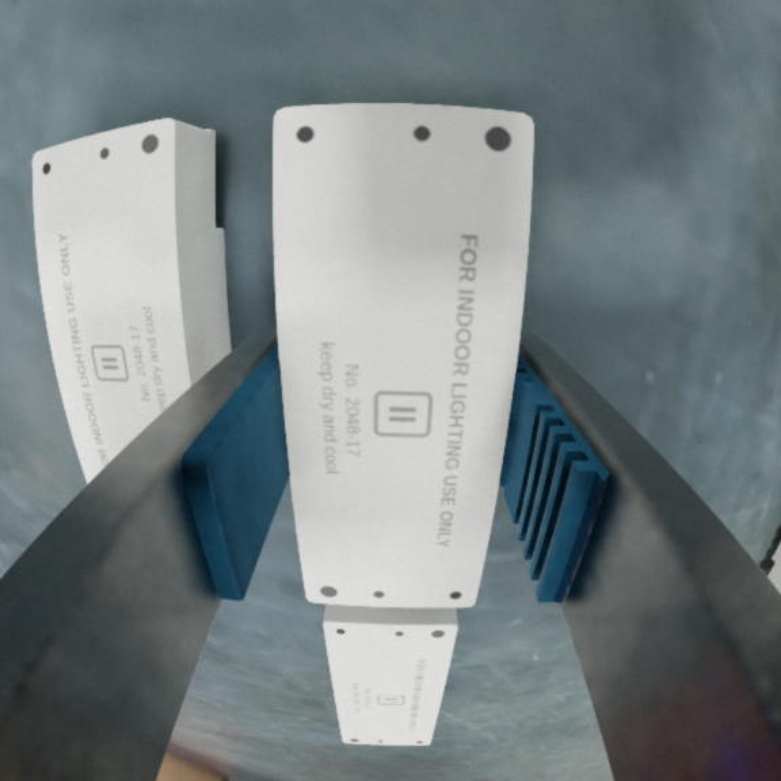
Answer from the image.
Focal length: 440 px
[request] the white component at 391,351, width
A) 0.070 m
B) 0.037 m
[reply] B) 0.037 m
